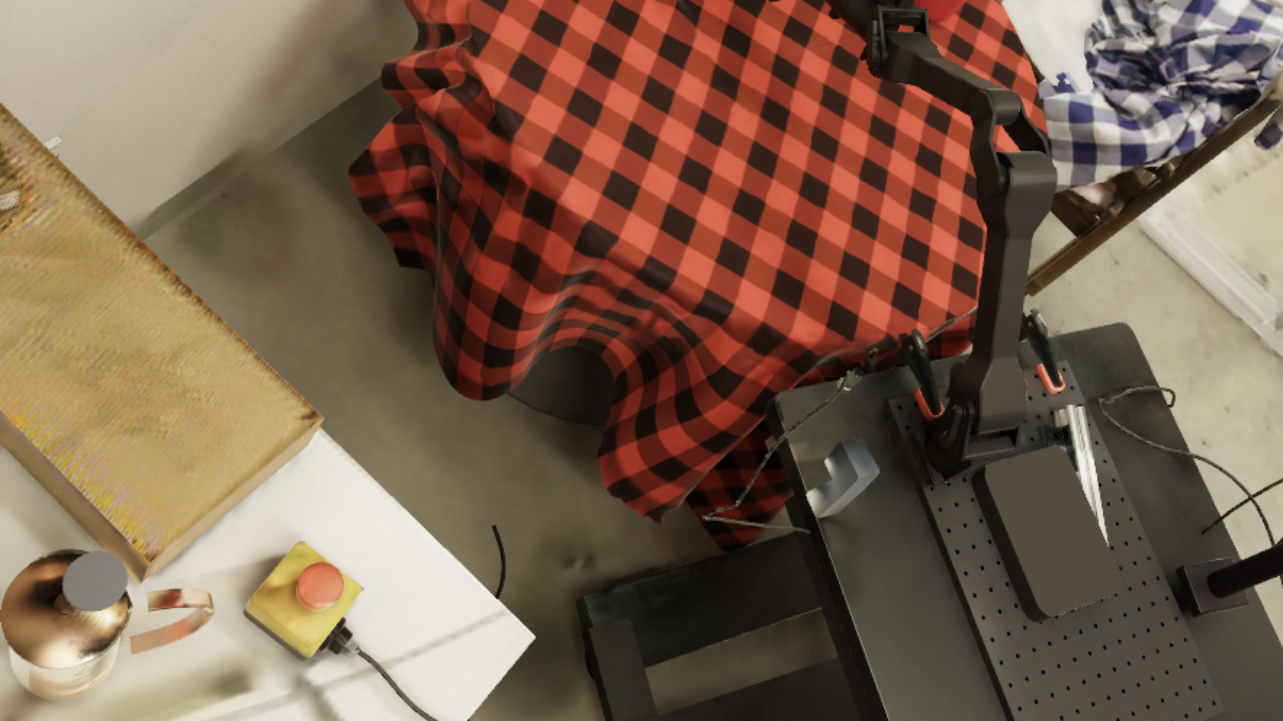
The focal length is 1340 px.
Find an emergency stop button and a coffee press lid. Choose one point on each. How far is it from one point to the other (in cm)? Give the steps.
Emergency stop button: pixel (311, 607), depth ~ 115.5 cm
Coffee press lid: pixel (70, 599), depth ~ 97.9 cm
Gap across the image ~ 13.3 cm
Depth gap = 115.5 - 97.9 = 17.6 cm
Total distance = sqrt(gap across the image**2 + depth gap**2) = sqrt(13.3**2 + 17.6**2) = 22.1 cm
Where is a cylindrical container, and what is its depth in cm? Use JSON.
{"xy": [83, 681], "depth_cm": 107.4}
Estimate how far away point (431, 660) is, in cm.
127.2
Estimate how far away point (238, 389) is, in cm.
123.6
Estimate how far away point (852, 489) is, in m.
1.24
